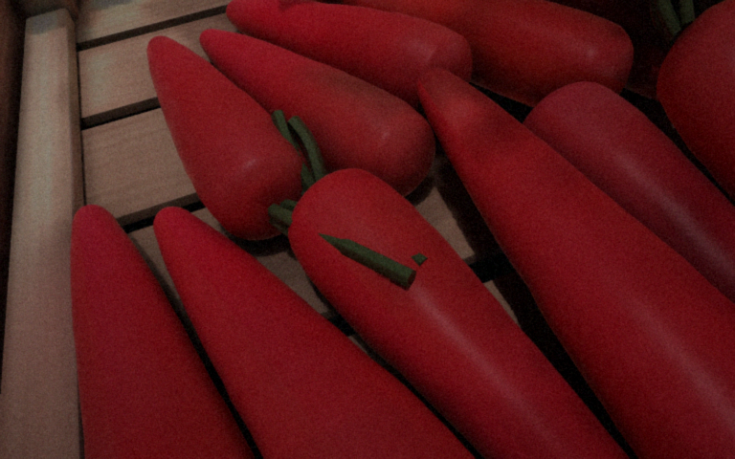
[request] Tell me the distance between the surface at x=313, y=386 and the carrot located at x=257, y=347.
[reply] approx. 0.7 inches
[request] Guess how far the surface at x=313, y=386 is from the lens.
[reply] approx. 4.2 inches
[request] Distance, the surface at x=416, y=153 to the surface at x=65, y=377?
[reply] approx. 5.0 inches
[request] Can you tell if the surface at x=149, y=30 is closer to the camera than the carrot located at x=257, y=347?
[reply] no
